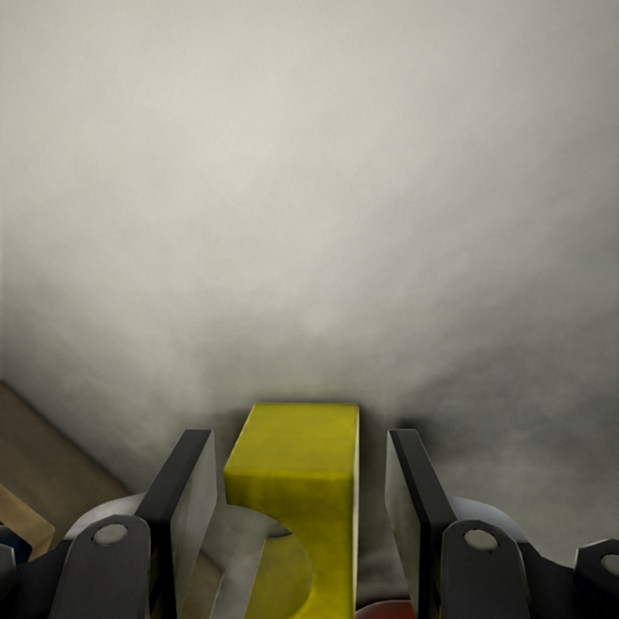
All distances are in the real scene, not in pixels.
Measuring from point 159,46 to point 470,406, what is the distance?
118 mm

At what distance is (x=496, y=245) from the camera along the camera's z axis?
0.11 meters

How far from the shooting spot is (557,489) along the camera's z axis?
0.422 ft

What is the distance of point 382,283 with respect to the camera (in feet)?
0.37

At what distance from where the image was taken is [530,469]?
0.417 feet

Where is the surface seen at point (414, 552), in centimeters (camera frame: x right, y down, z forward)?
(2.0, 4.5, 8.3)

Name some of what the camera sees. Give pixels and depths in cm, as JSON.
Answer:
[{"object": "yellow arch block", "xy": [271, 469], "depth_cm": 9.9}]

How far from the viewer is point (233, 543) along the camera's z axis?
0.481 feet

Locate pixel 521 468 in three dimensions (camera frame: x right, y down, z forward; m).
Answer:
(0.061, 0.046, 0.127)

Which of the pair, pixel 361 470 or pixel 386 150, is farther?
pixel 361 470

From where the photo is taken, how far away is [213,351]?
12.3cm

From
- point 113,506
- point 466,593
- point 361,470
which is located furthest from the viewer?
point 361,470

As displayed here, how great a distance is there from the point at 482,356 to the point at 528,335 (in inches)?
0.49

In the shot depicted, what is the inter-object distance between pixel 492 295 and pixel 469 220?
0.02m

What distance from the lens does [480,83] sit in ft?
0.31

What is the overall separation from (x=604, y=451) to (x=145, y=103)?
0.15 meters

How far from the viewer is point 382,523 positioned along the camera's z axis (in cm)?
13.8

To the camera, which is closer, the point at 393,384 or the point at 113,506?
the point at 113,506
